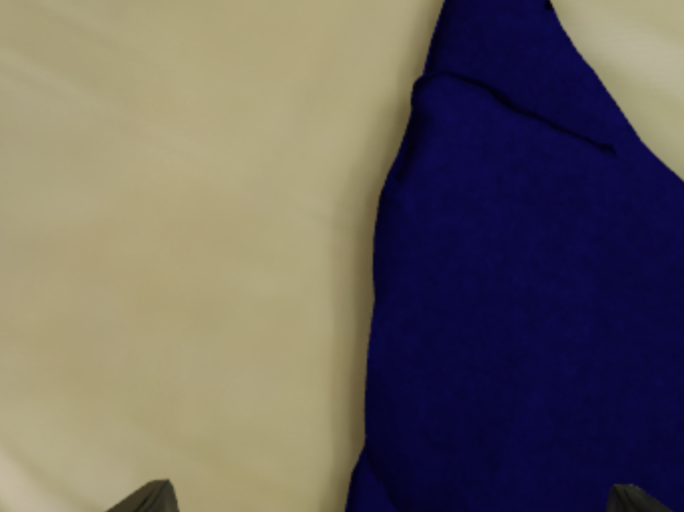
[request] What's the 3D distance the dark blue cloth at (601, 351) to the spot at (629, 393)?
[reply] 1.1 cm
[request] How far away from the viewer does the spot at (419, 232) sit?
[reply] 15.4 cm
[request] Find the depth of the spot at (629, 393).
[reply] 14.2 cm
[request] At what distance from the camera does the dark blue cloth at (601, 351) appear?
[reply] 14.6 cm
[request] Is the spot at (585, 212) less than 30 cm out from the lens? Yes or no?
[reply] Yes
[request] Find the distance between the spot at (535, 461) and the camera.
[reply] 13.9 cm
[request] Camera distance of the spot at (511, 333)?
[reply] 14.6 cm
